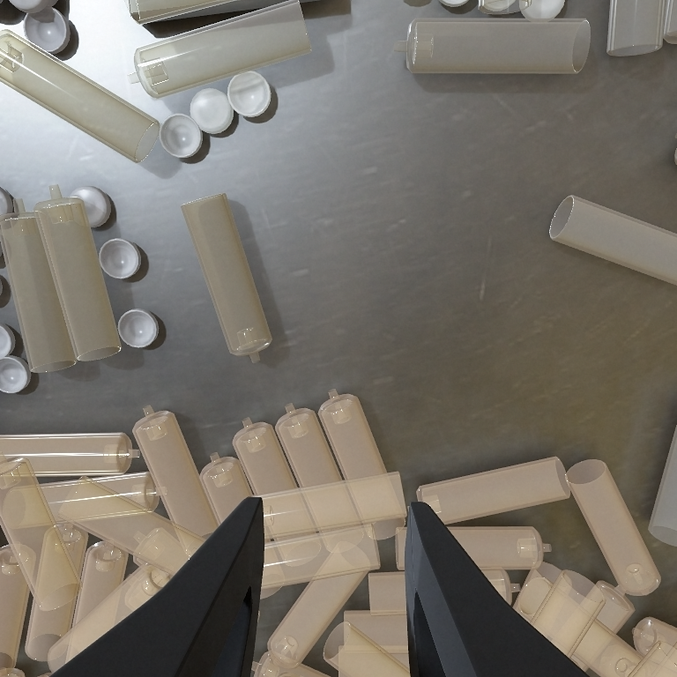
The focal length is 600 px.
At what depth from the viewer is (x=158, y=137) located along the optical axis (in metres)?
0.188

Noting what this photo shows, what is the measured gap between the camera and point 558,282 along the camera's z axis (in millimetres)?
197

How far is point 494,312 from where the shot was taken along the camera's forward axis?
0.200 metres

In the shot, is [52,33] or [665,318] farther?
[665,318]

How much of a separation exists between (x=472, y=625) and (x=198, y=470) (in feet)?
0.530

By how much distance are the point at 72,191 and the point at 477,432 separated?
0.509 ft

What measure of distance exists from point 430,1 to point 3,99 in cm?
13.4

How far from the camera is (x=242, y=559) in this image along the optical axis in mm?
86

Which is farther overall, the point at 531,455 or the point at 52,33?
the point at 531,455

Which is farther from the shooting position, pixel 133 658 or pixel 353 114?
pixel 353 114

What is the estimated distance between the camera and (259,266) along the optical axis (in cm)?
19.7

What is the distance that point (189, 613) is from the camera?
0.068m

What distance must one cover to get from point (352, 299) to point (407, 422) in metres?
0.048

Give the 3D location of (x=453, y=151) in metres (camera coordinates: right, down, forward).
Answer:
(0.036, -0.059, 0.188)

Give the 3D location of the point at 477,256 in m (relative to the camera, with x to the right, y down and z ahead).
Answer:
(0.045, -0.027, 0.196)

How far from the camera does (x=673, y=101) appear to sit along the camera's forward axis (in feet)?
0.603

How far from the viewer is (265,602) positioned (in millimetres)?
227
